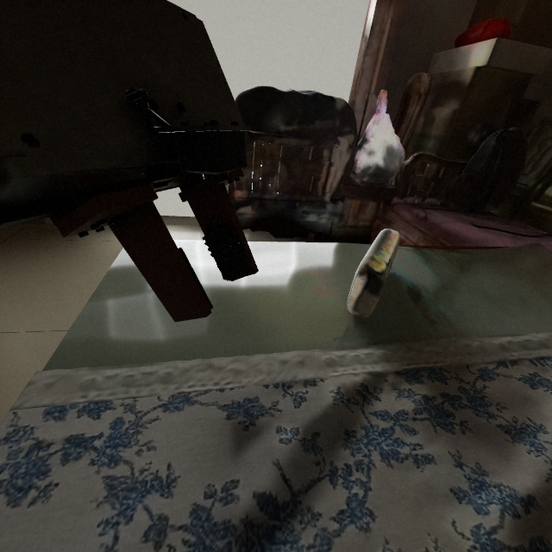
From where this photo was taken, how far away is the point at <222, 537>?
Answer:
0.163 meters.
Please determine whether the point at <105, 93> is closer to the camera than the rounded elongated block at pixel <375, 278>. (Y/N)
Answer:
Y.
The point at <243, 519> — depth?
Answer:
0.170 meters.
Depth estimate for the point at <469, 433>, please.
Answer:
0.237 meters.
